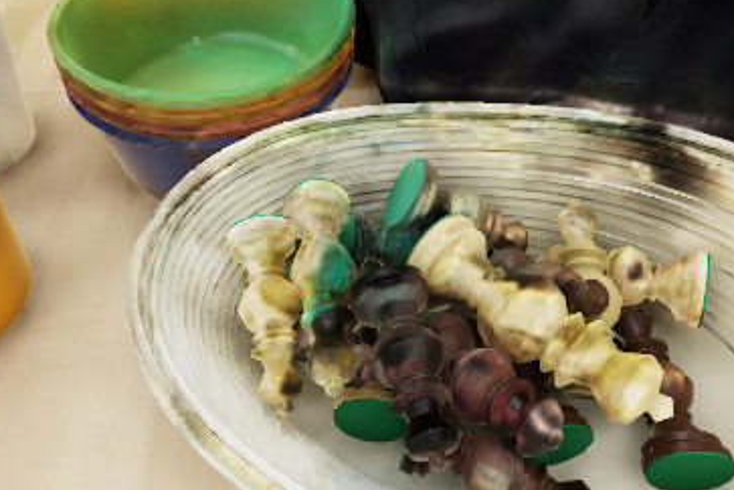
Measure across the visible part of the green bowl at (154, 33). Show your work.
Physical size ≈ 12.0 cm
Edges: (47, 27), (353, 27)
Size in the image = 353 - 47 = 306 px
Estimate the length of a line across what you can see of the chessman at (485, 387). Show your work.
Physical size ≈ 2.2 cm
Edges: (457, 418), (509, 362)
Size in the image = sqrt((509 - 457)^2 + (418 - 362)^2) = 76 px
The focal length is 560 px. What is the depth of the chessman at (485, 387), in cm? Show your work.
Depth = focal length * physical size / size in the image = 560 * 2.2 / 76 = 16.2 cm
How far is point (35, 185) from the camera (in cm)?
26.1
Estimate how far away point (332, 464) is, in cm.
16.3
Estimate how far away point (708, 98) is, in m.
0.20
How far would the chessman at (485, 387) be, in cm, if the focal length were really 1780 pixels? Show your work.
Depth = focal length * physical size / size in the image = 1780 * 2.2 / 76 = 51.5 cm
